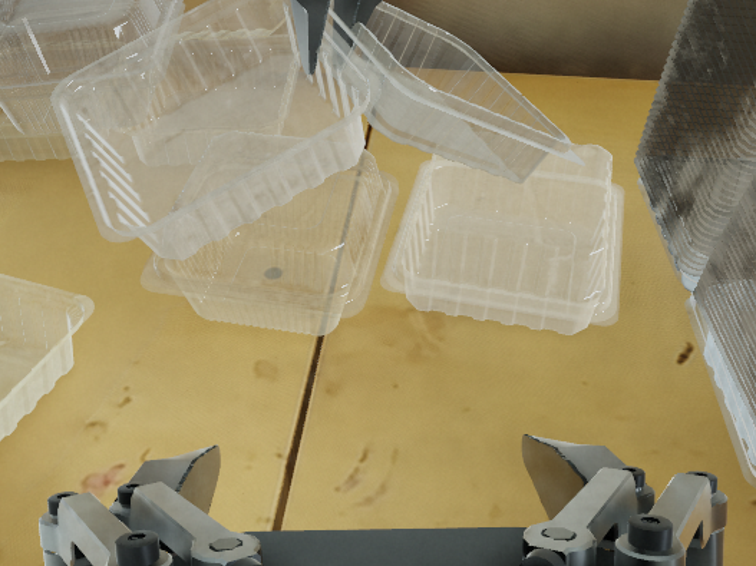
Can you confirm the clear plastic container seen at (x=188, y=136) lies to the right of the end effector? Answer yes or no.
No.

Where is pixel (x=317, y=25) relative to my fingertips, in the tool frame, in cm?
Left by 1.7 centimetres, up by 13.3 centimetres, forward by 6.5 centimetres.

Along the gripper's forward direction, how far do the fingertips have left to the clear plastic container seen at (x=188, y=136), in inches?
Roughly 3.9 inches.

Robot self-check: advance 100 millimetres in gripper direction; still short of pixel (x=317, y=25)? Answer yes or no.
No.

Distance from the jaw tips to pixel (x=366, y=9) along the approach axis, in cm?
Roughly 6.9 centimetres.

